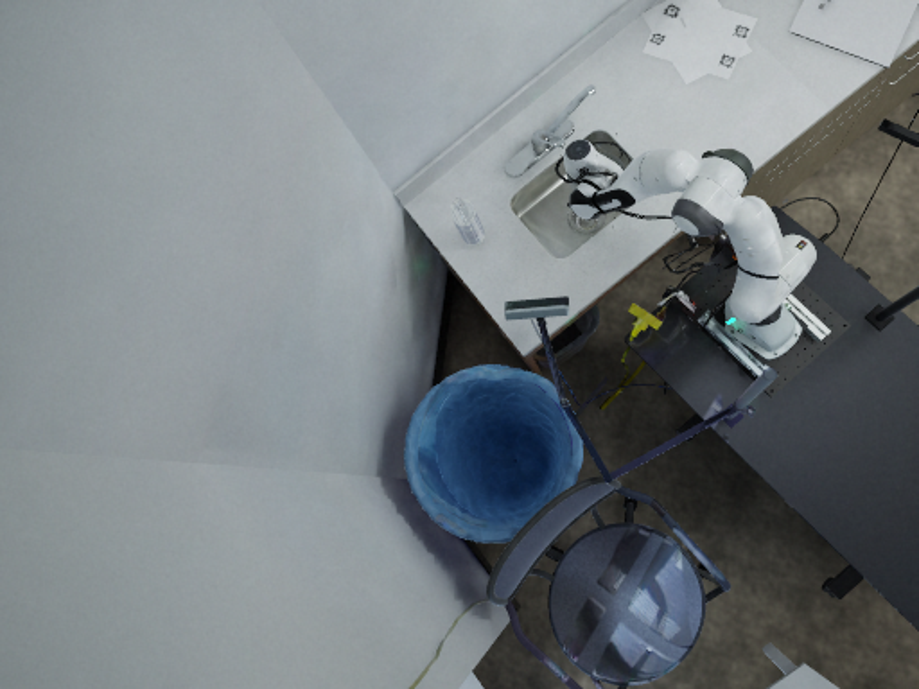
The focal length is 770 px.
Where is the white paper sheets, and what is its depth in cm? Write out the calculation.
Position in the image: (682, 27)
Endpoints: (657, 21), (742, 49)
Span in pixels = √((742 − 657)² + (49 − 21)²) = 89 px
Actual span ≈ 27.6 cm
Depth = focal length × actual span ÷ span in pixels = 770 × 27.6 ÷ 89 = 238.8 cm
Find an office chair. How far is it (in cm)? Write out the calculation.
Position in the image: (652, 607)
Endpoints: (537, 658), (674, 521)
Span in pixels = √((674 − 537)² + (658 − 521)²) = 194 px
Actual span ≈ 57.9 cm
Depth = focal length × actual span ÷ span in pixels = 770 × 57.9 ÷ 194 = 229.8 cm
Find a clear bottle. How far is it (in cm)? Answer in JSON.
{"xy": [469, 226], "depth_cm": 219.6}
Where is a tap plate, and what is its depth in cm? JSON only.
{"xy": [526, 158], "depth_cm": 237.2}
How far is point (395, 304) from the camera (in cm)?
248.0
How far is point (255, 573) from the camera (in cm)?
127.6
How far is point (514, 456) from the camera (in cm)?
291.1
